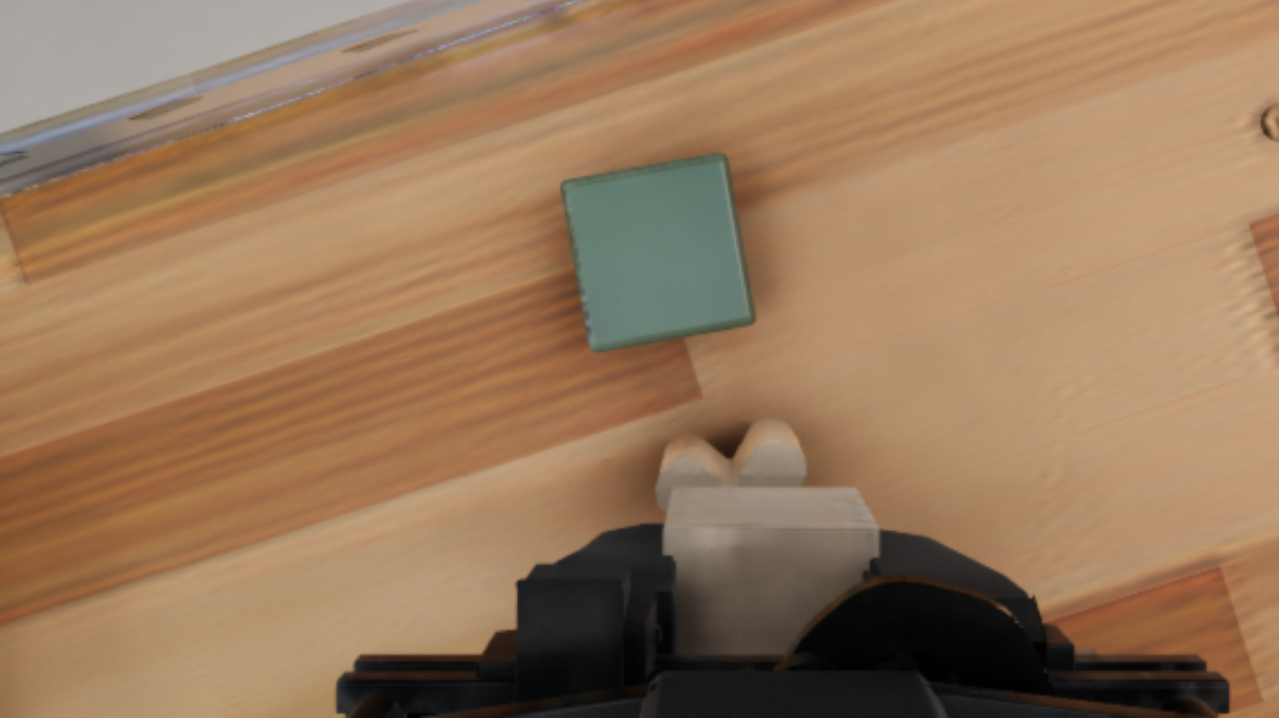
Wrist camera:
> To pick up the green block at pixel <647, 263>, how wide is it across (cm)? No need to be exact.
The true width of the green block at pixel <647, 263> is 3 cm.
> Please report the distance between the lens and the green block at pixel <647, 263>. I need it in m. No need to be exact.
The z-distance from the camera to the green block at pixel <647, 263> is 0.20 m.
